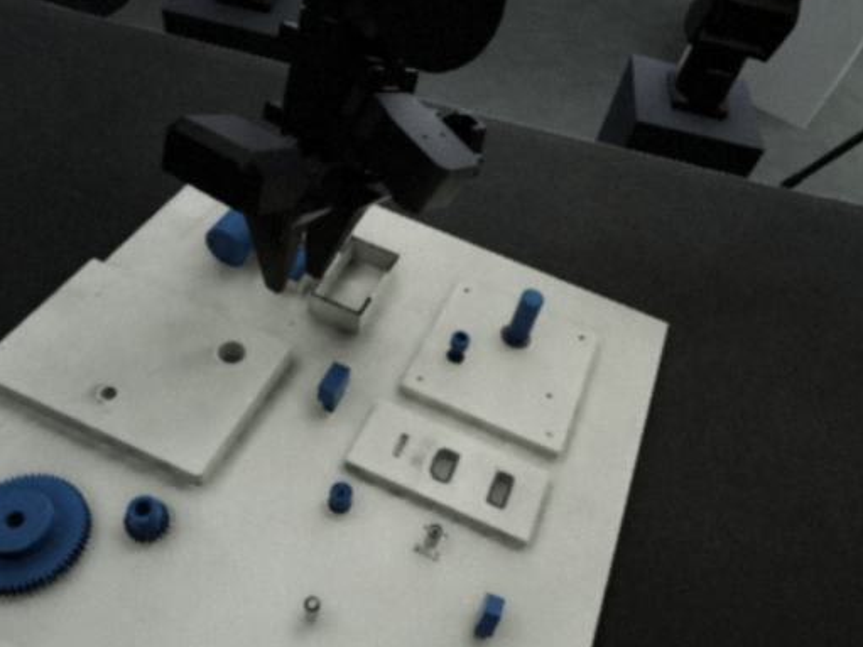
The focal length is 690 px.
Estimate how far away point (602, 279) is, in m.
0.560
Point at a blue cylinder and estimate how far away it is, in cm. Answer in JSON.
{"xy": [524, 306], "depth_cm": 45.3}
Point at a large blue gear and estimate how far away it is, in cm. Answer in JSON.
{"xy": [14, 551], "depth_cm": 33.4}
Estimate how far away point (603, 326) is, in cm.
51.8
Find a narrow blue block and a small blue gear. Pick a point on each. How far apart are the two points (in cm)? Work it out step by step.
Narrow blue block: at (488, 622), depth ≈ 35.0 cm
Small blue gear: at (139, 521), depth ≈ 35.2 cm
Difference in the image plane ≈ 18.5 cm
Depth difference = 35.2 - 35.0 = 0.2 cm
Total distance = sqrt(difference in the image plane^2 + depth difference^2) = sqrt(18.5^2 + 0.2^2) = 18.5 cm
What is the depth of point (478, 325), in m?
0.487
